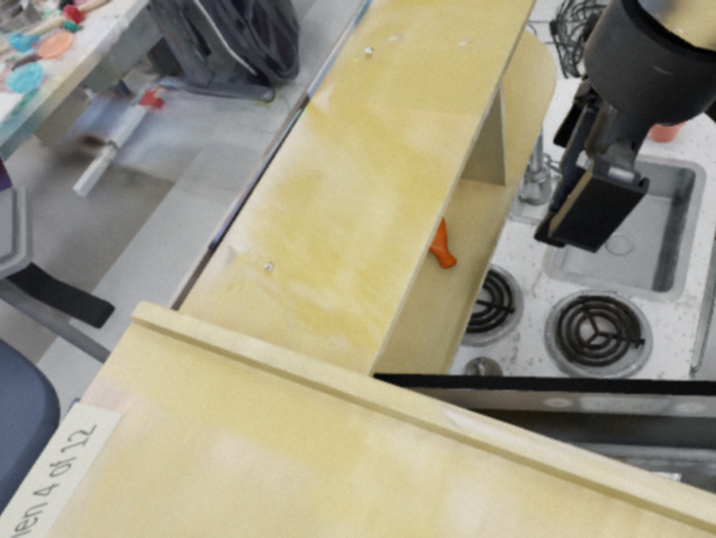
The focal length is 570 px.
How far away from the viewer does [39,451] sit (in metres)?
0.946

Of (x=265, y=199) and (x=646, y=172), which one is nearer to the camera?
(x=265, y=199)

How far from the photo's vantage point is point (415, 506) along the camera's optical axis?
0.923 ft

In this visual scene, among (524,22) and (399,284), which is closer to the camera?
(399,284)

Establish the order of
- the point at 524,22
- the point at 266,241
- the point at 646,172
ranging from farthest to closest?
the point at 646,172 > the point at 524,22 > the point at 266,241

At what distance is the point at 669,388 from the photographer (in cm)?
31.0

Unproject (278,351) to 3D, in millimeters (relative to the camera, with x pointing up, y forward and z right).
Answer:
(-47, 326, -45)

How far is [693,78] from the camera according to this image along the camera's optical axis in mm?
267

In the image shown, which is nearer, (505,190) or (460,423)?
(460,423)

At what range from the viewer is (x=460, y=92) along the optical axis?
45.4 centimetres

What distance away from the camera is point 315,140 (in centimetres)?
46.7

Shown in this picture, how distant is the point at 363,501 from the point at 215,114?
2016 mm

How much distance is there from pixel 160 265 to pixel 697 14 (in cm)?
172.4

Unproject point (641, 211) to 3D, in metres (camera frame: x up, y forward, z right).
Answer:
(0.092, 0.910, 0.456)

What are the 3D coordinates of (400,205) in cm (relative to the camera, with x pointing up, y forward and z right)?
(4.6, 40.8, 3.1)

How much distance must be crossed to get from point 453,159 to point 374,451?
0.723ft

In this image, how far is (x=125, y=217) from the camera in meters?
1.941

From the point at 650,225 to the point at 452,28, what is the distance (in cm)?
56.6

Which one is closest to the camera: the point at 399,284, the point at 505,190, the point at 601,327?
the point at 399,284

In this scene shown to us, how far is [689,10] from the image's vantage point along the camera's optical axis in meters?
0.236

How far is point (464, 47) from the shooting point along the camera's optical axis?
0.481 metres

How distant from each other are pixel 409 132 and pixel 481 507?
0.918 ft

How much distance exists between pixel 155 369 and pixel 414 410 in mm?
173
